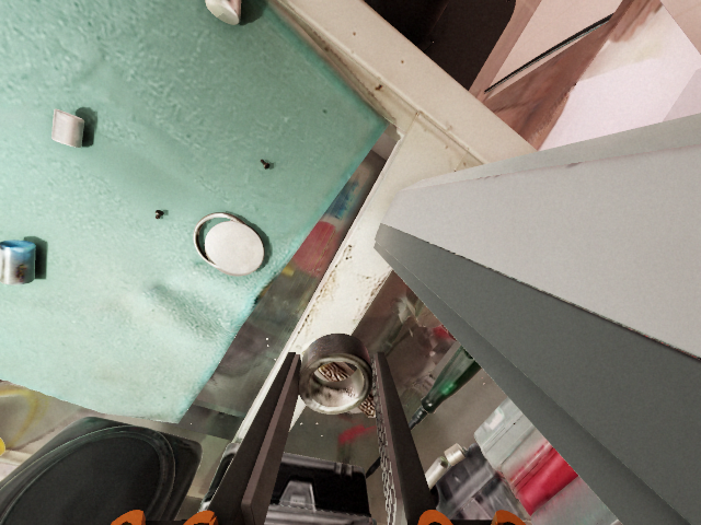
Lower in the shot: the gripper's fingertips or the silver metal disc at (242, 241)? the gripper's fingertips
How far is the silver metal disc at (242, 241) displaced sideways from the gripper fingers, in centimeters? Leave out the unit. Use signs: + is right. -7
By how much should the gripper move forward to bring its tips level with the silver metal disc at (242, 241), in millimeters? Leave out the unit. 37
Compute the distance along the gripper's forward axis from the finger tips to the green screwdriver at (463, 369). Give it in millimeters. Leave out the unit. 40
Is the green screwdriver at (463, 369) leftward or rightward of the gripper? right
